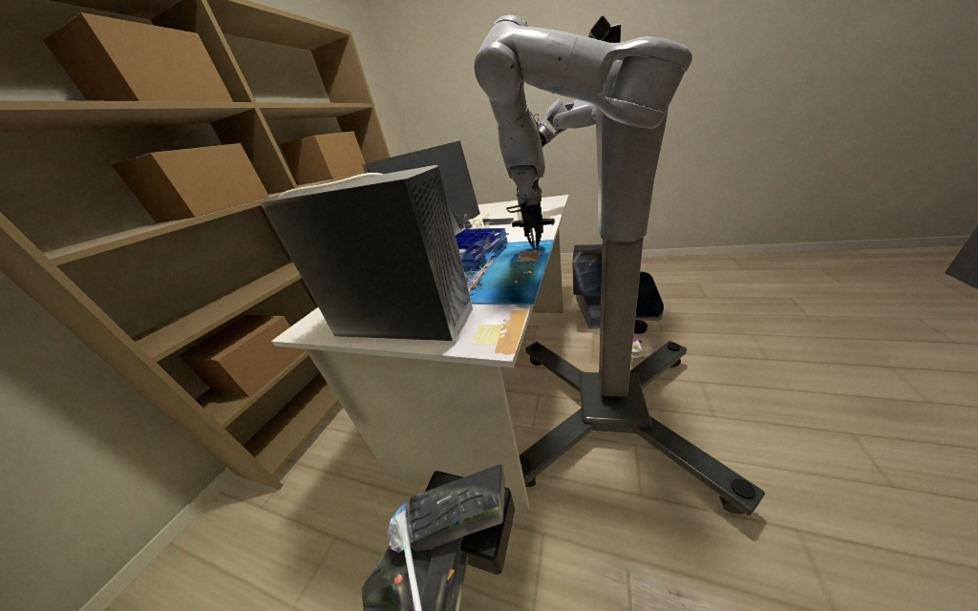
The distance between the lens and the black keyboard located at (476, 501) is 0.58 meters.
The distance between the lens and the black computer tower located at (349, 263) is 0.63 meters.
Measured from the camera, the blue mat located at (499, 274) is 0.94 meters away.
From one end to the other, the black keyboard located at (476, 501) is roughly 0.20 meters.
